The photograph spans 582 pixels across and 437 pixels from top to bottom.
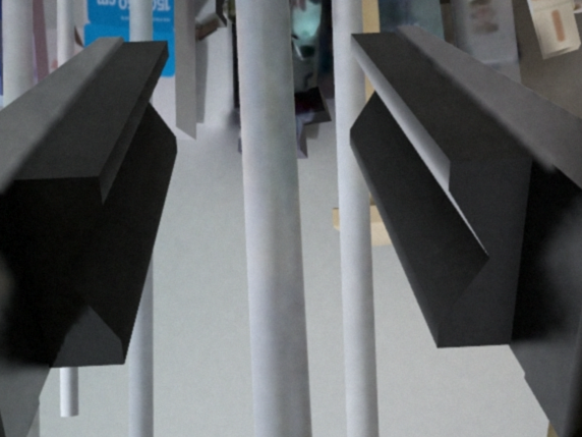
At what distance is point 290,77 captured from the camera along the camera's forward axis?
0.158 m

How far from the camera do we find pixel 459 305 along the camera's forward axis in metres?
0.073

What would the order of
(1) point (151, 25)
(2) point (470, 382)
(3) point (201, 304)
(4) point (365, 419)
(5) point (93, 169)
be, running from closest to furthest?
(5) point (93, 169) < (4) point (365, 419) < (1) point (151, 25) < (2) point (470, 382) < (3) point (201, 304)

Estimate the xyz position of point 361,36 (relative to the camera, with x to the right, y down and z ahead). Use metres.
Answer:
(0.012, -0.031, 0.126)

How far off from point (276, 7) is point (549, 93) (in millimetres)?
1370

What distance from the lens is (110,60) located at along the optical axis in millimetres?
112

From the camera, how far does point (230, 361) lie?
150.0cm

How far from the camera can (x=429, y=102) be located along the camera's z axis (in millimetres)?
86

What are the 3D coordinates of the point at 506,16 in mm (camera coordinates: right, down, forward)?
(357, -334, 1240)

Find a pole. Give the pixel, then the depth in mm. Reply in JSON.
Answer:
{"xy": [276, 87], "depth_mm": 155}

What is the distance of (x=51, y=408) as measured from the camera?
5.144 feet

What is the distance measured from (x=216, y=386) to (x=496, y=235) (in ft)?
4.854

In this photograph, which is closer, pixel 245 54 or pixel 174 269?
pixel 245 54

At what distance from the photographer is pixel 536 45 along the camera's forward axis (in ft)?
4.713

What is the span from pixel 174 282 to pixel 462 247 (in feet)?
4.911

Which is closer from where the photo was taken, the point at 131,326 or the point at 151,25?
the point at 131,326

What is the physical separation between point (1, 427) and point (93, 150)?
27 mm

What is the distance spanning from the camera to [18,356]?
6.4 cm
